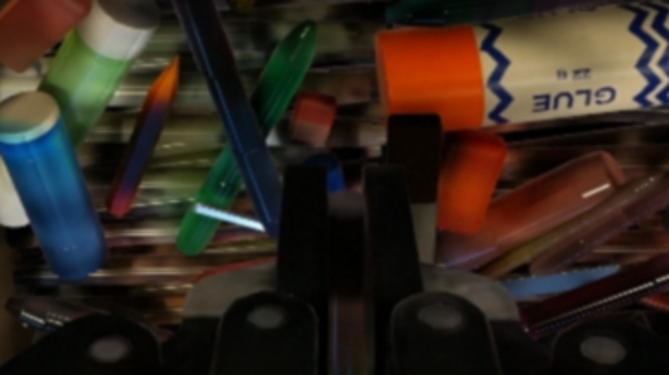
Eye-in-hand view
Prompt: lateral/vertical alignment correction for the dark purple pen at pixel (600, 302)
A: right: 6.7 centimetres and up: 6.9 centimetres
B: left: 6.7 centimetres and up: 6.9 centimetres
C: left: 6.7 centimetres and down: 6.9 centimetres
D: right: 6.7 centimetres and down: 6.9 centimetres
Response: D

Prompt: Left or right: which way must the jaws travel to line up with the green glue stick at pixel (109, 39)?
A: right
B: left
Response: B

Prompt: Determine whether the blue glue stick at pixel (45, 142) is within 4 centimetres of the end-effector fingertips.
A: No
B: Yes
Response: A

Prompt: Distance from the jaw tips to the navy pen at pixel (226, 98) along the approach axis?
A: 3.2 centimetres
B: 6.4 centimetres
Response: B

Prompt: Follow the gripper's pointing line: does it get within 3.6 centimetres of the navy pen at pixel (226, 98)?
A: No
B: Yes
Response: B

